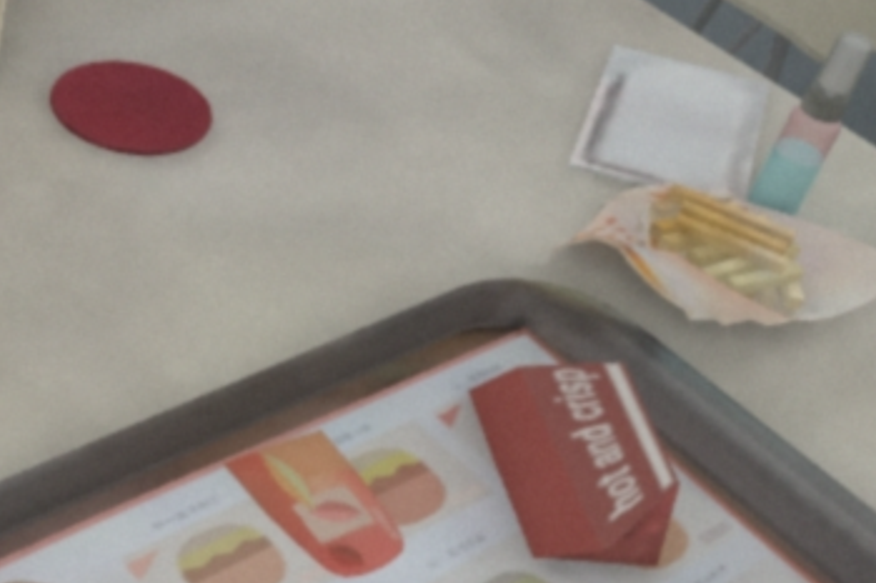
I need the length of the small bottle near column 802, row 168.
It measures roughly 70mm.

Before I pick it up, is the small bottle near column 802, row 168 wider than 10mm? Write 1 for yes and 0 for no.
1

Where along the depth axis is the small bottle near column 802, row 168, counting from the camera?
Looks like 831mm.

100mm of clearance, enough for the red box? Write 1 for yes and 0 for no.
1

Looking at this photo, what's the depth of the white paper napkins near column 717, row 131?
It's roughly 920mm from the lens.

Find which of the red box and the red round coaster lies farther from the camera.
The red round coaster, I'd say.

